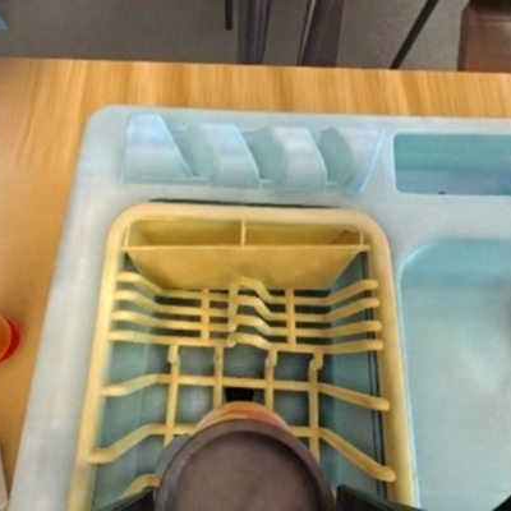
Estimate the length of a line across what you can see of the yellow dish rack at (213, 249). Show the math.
Physical size: about 12.8 cm
Edge pixels: (90, 356), (400, 353)
Size in the image = sqrt((400 - 90)^2 + (356 - 353)^2) = 310 px
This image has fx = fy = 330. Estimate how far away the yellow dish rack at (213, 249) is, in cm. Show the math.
Depth = focal length * physical size / size in the image = 330 * 12.8 / 310 = 13.6 cm
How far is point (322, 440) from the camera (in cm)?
18.3
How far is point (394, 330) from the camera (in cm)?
13.7
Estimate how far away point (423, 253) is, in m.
0.174
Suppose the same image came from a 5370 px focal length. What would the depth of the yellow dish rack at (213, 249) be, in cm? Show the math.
Depth = focal length * physical size / size in the image = 5370 * 12.8 / 310 = 221.7 cm
